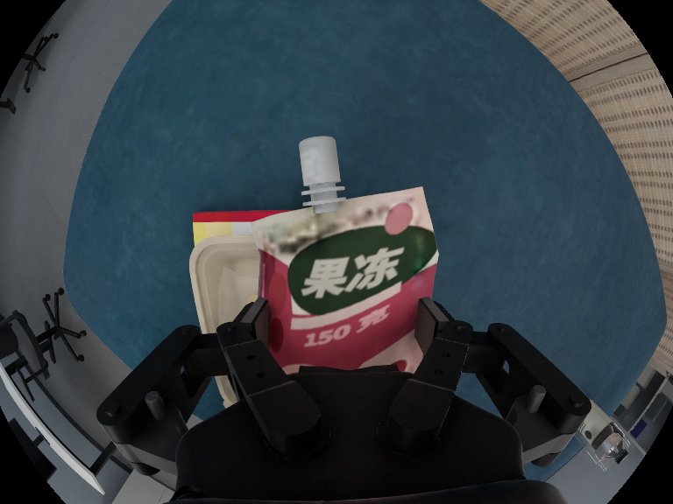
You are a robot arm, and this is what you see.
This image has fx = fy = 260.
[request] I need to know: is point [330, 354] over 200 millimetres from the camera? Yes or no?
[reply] no
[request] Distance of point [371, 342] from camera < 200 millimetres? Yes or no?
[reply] yes
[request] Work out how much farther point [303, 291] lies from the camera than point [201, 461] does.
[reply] Close to 77 millimetres.
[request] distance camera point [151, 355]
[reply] I'd say 66 millimetres.
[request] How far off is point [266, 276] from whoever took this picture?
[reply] Roughly 125 millimetres from the viewpoint.
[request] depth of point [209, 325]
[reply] The depth is 203 millimetres.
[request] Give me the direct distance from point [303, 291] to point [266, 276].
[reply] It comes to 25 millimetres.
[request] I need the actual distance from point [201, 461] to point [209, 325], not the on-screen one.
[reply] Just about 190 millimetres.
